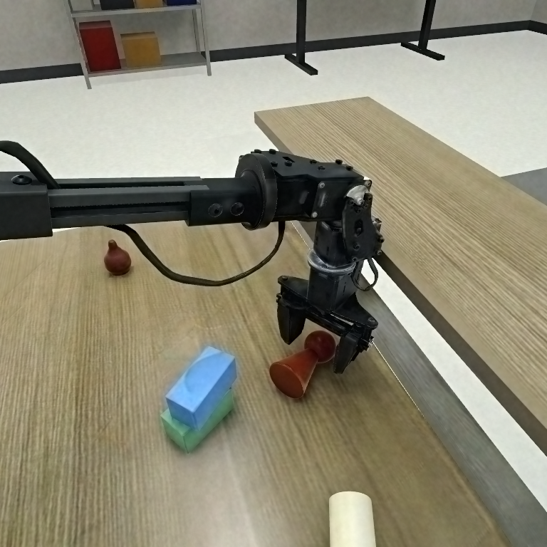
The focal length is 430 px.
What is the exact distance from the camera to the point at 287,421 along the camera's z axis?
381 millimetres

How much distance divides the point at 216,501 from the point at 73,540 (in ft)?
0.345

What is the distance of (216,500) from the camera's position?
33.0cm

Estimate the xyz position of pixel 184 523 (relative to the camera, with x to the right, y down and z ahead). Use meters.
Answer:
(-0.066, 0.186, 0.318)

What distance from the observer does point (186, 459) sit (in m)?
0.356

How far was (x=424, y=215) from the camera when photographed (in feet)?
1.285

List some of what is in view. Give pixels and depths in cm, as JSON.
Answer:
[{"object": "red pawn", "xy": [323, 349], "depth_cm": 41.0}, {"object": "blue block", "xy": [220, 372], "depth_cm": 35.0}, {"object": "green block", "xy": [172, 431], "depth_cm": 35.2}]

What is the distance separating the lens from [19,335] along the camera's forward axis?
0.464 meters

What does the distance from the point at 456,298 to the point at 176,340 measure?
282mm

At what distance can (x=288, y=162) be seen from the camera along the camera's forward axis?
28.8cm

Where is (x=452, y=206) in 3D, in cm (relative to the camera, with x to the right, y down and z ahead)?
(16.8, -6.3, 40.2)

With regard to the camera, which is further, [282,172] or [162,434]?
[162,434]

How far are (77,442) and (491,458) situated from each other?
349mm

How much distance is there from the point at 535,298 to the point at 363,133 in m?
0.313

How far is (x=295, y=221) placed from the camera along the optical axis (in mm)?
645

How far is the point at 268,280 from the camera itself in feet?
1.732

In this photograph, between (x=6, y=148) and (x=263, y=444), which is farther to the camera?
(x=263, y=444)

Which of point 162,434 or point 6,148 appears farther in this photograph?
point 162,434
